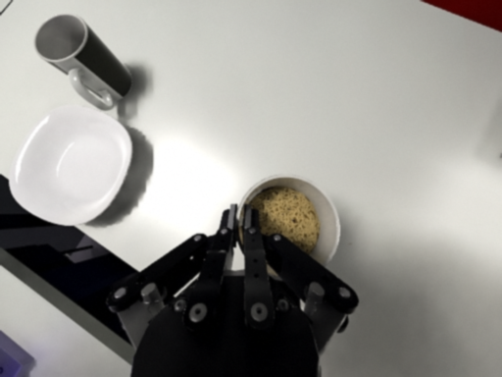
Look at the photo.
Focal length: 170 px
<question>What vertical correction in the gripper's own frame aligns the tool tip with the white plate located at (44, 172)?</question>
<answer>Down: 0.8 inches.</answer>
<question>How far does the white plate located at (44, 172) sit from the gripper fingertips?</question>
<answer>About 16.4 inches.</answer>
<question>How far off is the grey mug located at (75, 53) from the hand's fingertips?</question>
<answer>About 13.9 inches.</answer>
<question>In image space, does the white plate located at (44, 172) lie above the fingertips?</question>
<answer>Yes.</answer>
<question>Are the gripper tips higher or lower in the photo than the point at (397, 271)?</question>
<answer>Higher.</answer>
